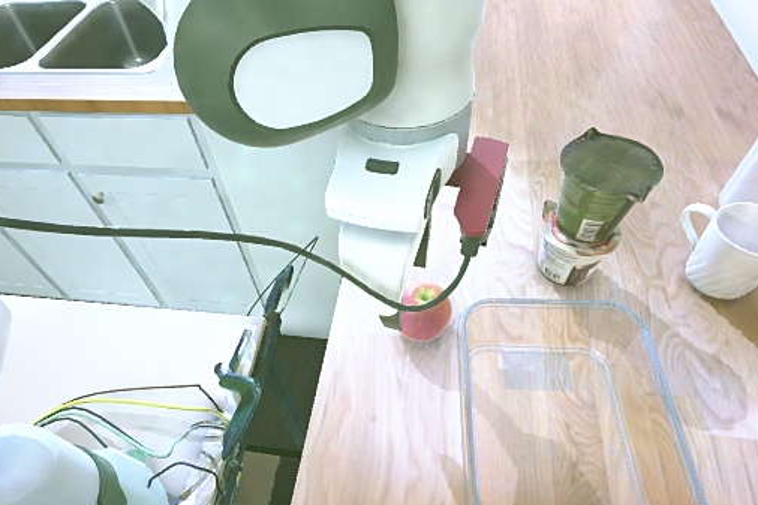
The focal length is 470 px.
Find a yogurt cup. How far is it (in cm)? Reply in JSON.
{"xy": [569, 256], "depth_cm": 54.1}
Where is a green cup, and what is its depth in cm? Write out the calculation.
Position in the image: (619, 182)
Opposite edges: (563, 147), (628, 212)
Span in pixels = sqrt((628 - 563)^2 + (212 - 147)^2) = 92 px
True span ≈ 9.6 cm
Distance = focal length * true span / span in pixels = 470 * 9.6 / 92 = 49.0 cm
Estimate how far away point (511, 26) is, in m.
0.99
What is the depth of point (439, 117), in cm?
28.1
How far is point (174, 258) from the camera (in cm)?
140.1
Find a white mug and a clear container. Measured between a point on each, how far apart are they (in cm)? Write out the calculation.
White mug: pixel (740, 228), depth ≈ 55.0 cm
Clear container: pixel (558, 373), depth ≈ 51.7 cm
Offset across the image ≈ 28.4 cm
Depth offset = 55.0 - 51.7 = 3.3 cm
Total distance = sqrt(offset across the image^2 + depth offset^2) = sqrt(28.4^2 + 3.3^2) = 28.6 cm
